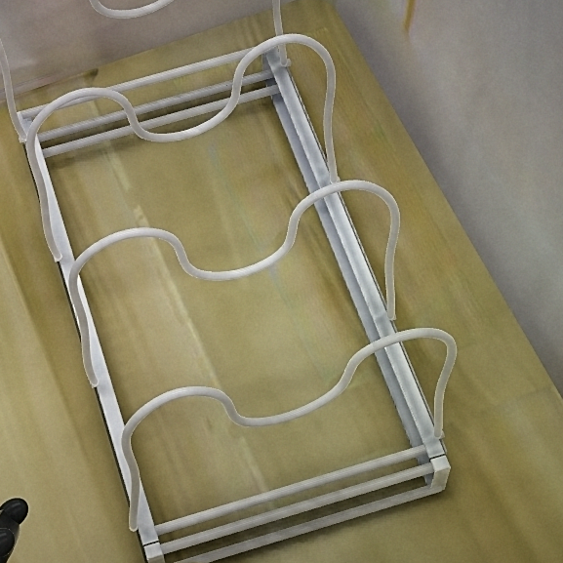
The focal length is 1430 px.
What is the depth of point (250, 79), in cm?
94.7
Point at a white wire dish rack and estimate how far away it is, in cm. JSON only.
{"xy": [281, 83], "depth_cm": 92.1}
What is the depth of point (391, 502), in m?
0.815
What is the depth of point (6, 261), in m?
0.916
